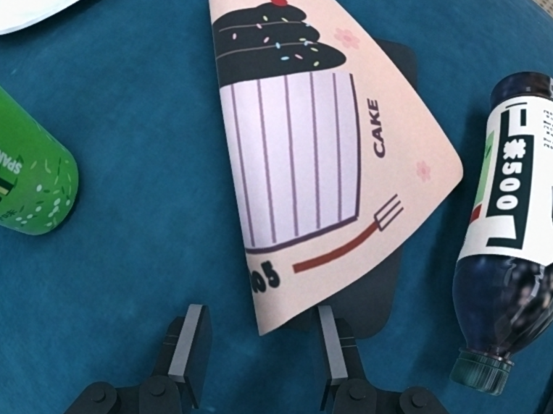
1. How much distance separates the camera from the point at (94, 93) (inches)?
About 6.9 in
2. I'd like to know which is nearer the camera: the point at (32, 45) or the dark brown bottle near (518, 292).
The dark brown bottle near (518, 292)
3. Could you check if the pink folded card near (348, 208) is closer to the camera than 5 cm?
Nope
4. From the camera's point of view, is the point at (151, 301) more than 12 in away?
Nope
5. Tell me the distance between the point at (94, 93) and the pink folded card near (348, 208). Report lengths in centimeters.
About 17.3 cm
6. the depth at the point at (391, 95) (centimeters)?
About 17.0 cm
